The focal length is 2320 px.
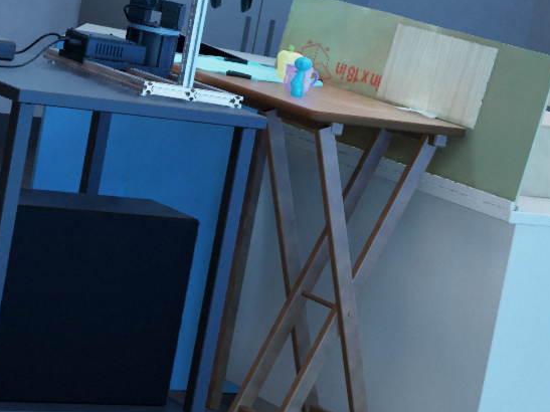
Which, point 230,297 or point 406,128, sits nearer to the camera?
point 406,128

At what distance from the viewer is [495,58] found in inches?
163.38

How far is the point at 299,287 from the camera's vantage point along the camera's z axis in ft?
13.93

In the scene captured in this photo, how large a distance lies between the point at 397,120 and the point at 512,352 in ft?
1.50

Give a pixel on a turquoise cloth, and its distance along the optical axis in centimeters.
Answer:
(253,74), 442.9 centimeters

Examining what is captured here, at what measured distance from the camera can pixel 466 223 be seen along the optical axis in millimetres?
4157

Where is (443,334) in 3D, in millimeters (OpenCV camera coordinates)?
(305, 231, 4185)

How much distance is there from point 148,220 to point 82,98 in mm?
288

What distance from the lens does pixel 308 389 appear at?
162.96 inches

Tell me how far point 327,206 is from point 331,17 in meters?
0.64

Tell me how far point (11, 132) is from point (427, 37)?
964 millimetres

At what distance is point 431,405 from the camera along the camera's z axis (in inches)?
165.31

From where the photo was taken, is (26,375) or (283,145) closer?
(26,375)

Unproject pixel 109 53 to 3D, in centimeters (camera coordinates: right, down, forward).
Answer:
(-29.0, -26.6, 406.2)

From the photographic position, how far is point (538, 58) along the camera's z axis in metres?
4.06

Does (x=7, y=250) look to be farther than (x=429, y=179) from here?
No

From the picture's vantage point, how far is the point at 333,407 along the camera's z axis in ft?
14.58

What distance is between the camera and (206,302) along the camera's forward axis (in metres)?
3.96
